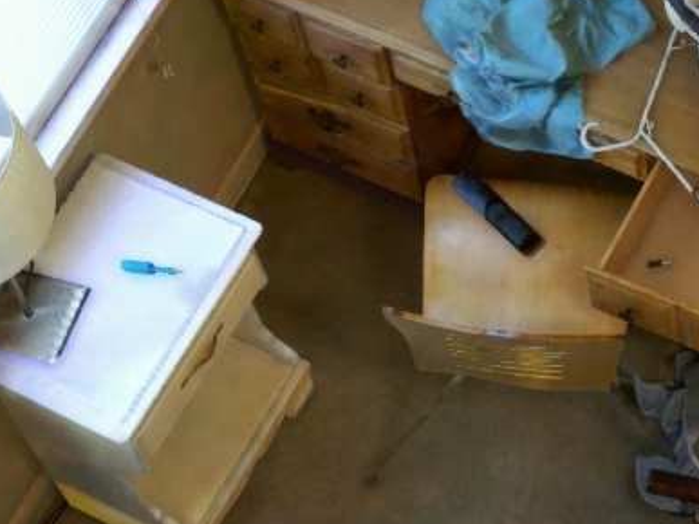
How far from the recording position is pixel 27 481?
16.693 feet

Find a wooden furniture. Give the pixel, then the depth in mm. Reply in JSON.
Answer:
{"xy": [320, 37], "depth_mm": 4768}

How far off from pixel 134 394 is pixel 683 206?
103.1 cm

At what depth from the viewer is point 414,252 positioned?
17.501ft

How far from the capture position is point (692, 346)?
4.454 metres

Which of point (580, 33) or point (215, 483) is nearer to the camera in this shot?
point (580, 33)

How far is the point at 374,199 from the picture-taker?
5404mm

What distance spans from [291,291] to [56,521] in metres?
0.672

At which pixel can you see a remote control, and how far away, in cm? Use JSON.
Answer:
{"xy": [490, 212], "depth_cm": 483.0}

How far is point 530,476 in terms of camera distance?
507.3 centimetres

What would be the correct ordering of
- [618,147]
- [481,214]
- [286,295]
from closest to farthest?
[618,147] < [481,214] < [286,295]

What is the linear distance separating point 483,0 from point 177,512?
3.844 ft

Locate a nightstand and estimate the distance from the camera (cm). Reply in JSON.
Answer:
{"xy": [156, 420], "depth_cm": 457.2}

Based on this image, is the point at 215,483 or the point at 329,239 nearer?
the point at 215,483

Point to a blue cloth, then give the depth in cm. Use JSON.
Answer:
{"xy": [531, 18], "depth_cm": 457.3}

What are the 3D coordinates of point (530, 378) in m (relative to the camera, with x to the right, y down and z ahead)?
(0.323, 0.208, 4.594)

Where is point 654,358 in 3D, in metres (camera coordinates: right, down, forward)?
(0.611, 0.194, 5.146)

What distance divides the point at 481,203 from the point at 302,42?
453 mm

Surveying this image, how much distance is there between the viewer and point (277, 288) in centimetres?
534.4

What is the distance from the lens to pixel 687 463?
483.4cm

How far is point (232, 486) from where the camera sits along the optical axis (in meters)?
5.000

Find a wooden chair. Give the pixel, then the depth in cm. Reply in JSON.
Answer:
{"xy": [517, 300], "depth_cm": 477.6}
